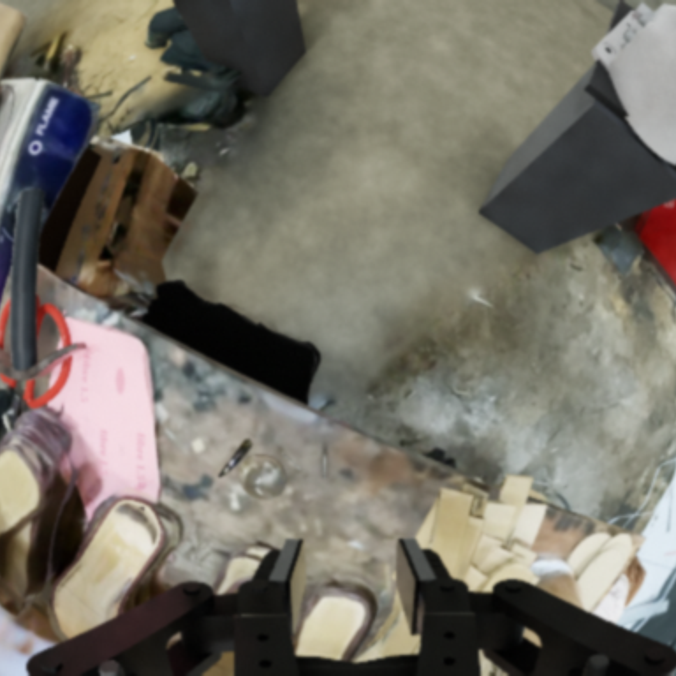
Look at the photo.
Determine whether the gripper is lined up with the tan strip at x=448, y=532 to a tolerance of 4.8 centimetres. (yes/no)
No
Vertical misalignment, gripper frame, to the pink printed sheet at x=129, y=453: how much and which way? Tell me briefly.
It's 0.6 centimetres up.
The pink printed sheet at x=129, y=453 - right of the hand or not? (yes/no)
No
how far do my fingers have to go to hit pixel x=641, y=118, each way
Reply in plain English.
27.6 centimetres right, 30.3 centimetres up and 8.5 centimetres forward, relative to the hand.
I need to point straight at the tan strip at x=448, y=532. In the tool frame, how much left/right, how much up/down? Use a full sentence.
It's 6.8 centimetres right and 3.6 centimetres down in the gripper's frame.
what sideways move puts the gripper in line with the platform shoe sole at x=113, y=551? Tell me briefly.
Something like 18.5 centimetres left.
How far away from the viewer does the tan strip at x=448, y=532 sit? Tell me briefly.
Looks like 23.5 centimetres.
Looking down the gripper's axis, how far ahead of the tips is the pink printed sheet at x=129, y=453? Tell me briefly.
Around 15.0 centimetres to go.
